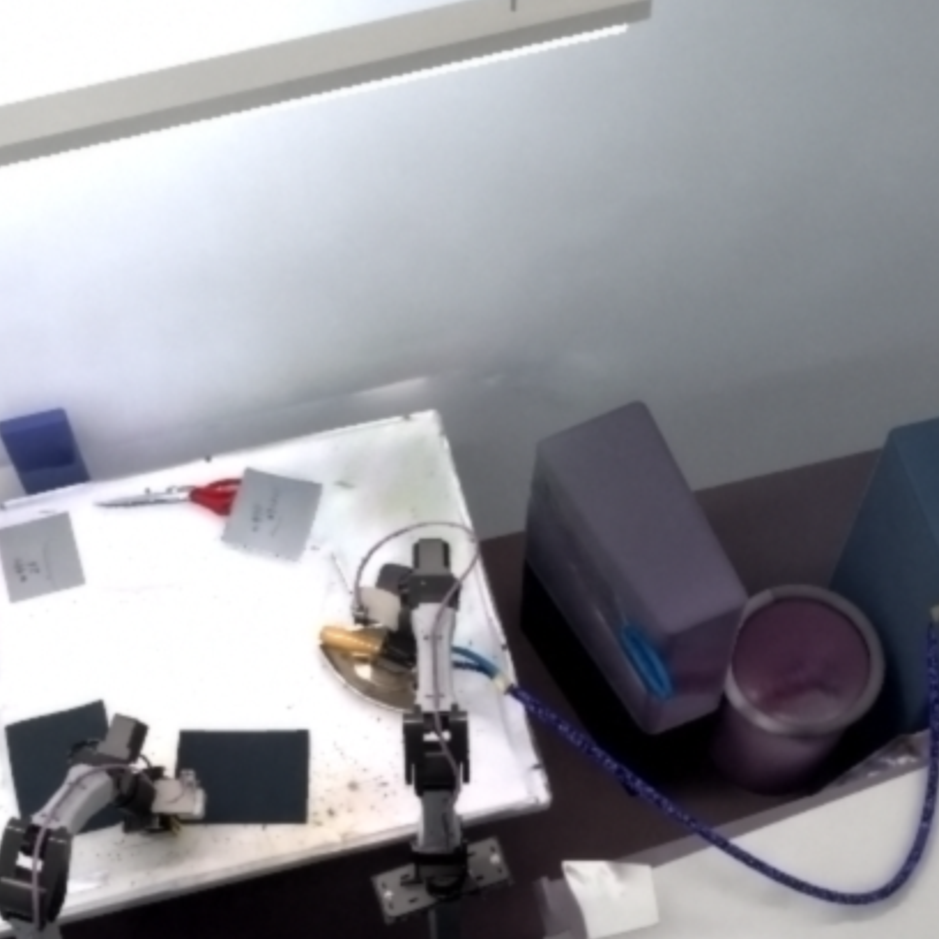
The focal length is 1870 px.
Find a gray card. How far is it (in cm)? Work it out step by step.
Pixel: (49, 569)
Endpoints: (2, 566), (78, 547)
Span in pixels = √((78 − 2)² + (566 − 547)²) = 78 px
Real span ≈ 13.2 cm
Distance = focal length × real span ÷ span in pixels = 1870 × 13.2 ÷ 78 = 316.5 cm
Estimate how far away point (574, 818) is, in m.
3.785
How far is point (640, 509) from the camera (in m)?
3.181
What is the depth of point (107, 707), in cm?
308.7
